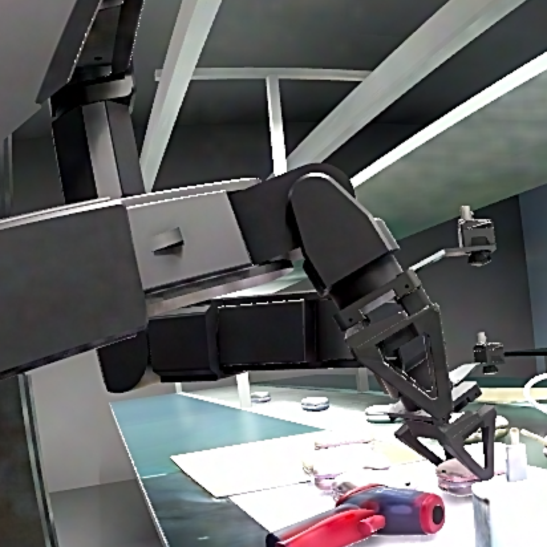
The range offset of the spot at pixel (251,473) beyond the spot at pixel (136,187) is 0.193 m.
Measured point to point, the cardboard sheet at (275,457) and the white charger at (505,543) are 0.801 m apart.
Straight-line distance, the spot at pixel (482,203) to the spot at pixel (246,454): 0.787 m.
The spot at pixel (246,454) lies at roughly 1.199 m from the camera.
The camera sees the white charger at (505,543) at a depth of 0.349 m.
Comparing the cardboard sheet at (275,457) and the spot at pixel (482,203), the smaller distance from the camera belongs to the cardboard sheet at (275,457).
